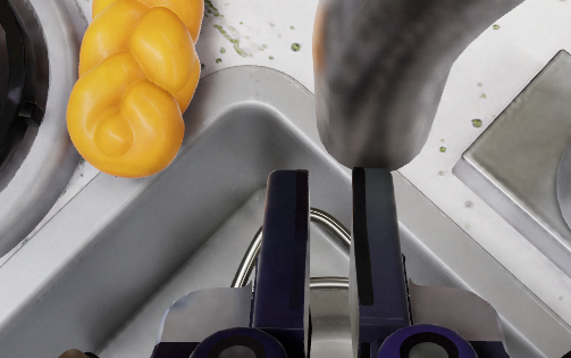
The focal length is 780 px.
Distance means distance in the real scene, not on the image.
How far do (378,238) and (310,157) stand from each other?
0.500ft

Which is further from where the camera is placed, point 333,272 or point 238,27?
point 333,272

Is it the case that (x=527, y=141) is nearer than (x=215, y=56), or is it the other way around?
(x=527, y=141)

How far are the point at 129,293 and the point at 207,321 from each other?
20.4 centimetres

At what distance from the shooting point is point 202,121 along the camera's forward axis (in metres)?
0.26

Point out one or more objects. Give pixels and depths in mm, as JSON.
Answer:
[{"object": "orange toy food", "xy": [136, 134], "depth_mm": 238}]

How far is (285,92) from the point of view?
0.26 metres

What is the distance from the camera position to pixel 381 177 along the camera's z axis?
0.12 meters

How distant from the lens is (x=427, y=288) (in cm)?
10.5

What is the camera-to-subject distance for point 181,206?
11.09 inches

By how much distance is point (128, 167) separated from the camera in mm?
241

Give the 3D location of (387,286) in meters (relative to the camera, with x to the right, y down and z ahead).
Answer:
(0.014, 0.014, 0.102)

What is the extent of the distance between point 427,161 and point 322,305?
2.54 inches

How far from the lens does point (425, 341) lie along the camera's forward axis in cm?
9.0

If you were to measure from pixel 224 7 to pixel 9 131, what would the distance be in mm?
83

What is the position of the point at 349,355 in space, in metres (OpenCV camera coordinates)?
(0.025, 0.069, 0.302)

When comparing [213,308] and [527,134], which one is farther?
[527,134]

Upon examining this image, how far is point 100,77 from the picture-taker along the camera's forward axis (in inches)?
9.46
